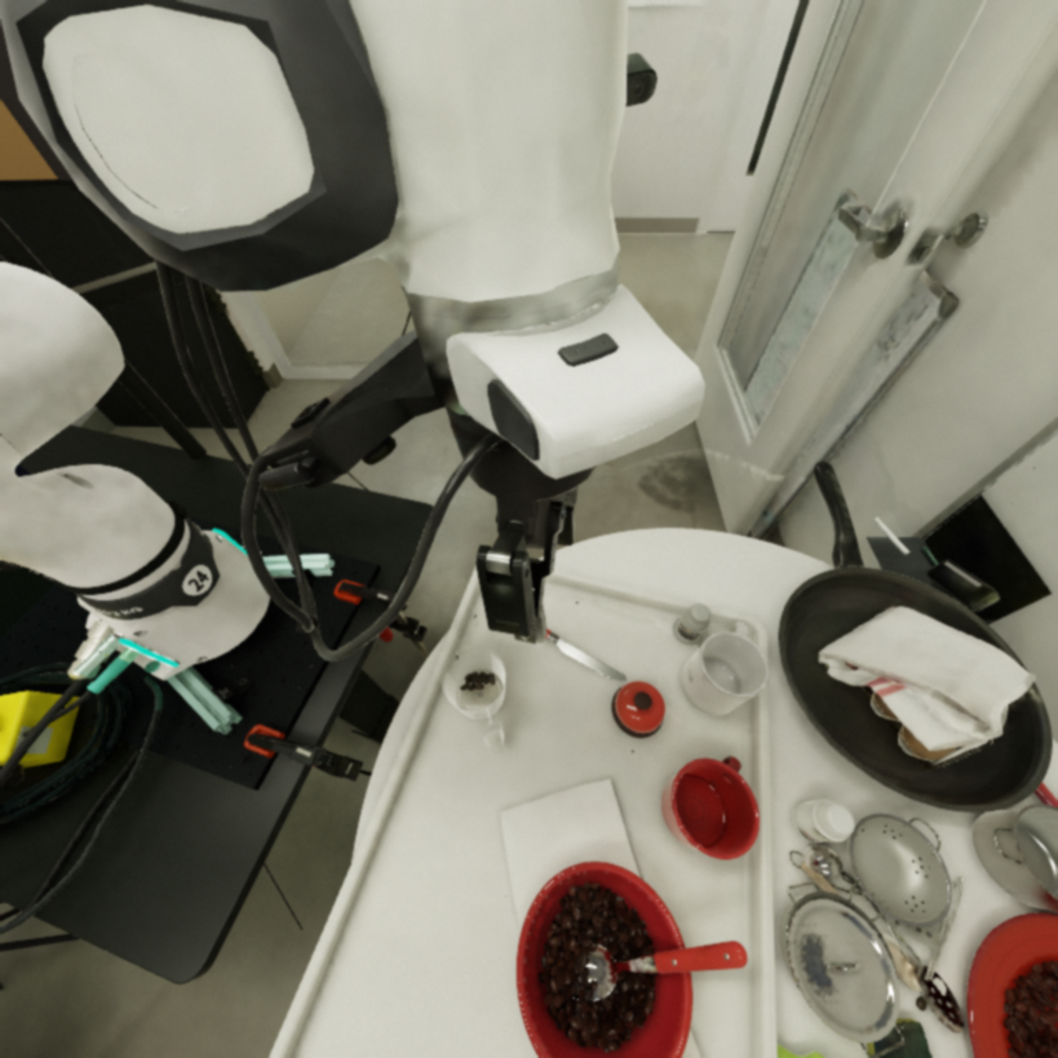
(1) Need depth of the red plate @ (987, 969) from the camera. [mm] Digits only.
Solution: 439
(2) Need depth of the red bowl @ (650, 1042) from the camera. [mm] Digits only.
Solution: 405
(3) Need depth of the utensil @ (927, 971) from the camera. [mm] Digits only.
Solution: 448
(4) Need depth of the red mug @ (711, 791) from the camera. [mm] Digits only.
Solution: 545
